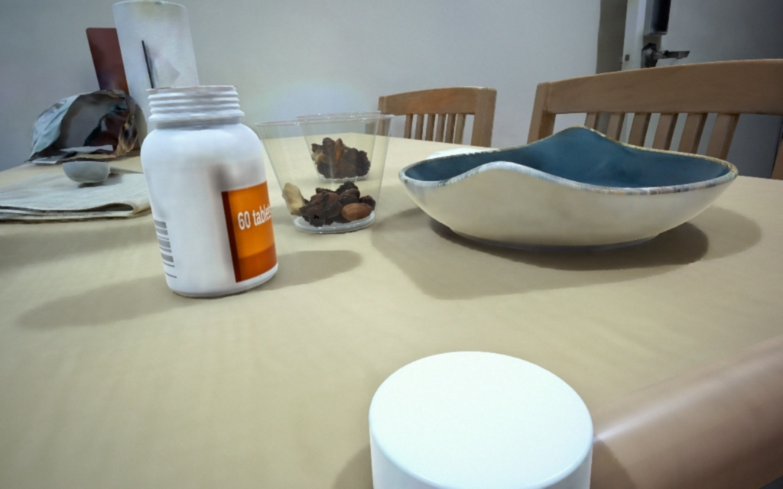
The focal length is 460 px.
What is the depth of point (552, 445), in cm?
8.2
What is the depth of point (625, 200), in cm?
19.4
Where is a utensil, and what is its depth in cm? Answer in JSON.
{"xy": [82, 173], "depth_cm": 46.6}
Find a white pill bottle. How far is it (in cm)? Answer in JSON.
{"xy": [225, 239], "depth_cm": 19.4}
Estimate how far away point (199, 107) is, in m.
0.185
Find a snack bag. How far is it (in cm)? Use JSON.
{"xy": [115, 109], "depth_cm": 100.8}
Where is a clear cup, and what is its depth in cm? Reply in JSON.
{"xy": [325, 161], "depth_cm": 26.5}
